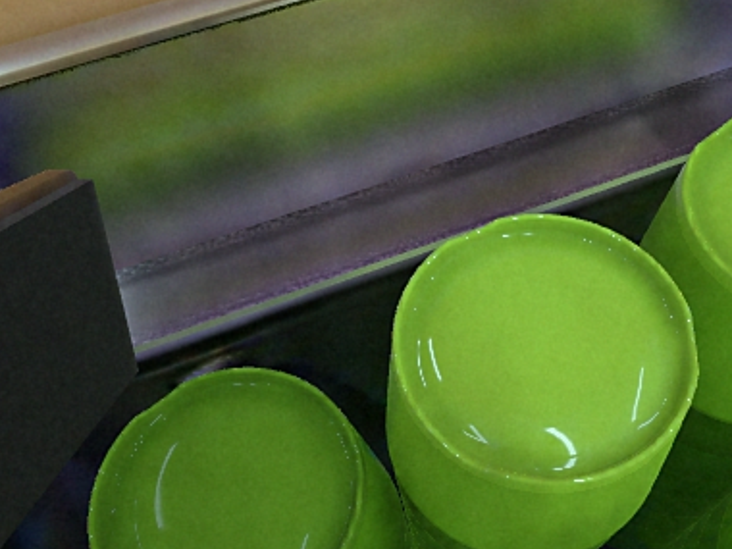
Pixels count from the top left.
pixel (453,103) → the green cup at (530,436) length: 13.4 centimetres.
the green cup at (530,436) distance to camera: 19.2 centimetres.
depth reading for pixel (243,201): 27.1 centimetres.
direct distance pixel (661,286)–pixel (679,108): 11.4 centimetres.
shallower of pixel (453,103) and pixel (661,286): Pixel (661,286).
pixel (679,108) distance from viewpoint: 29.2 centimetres.
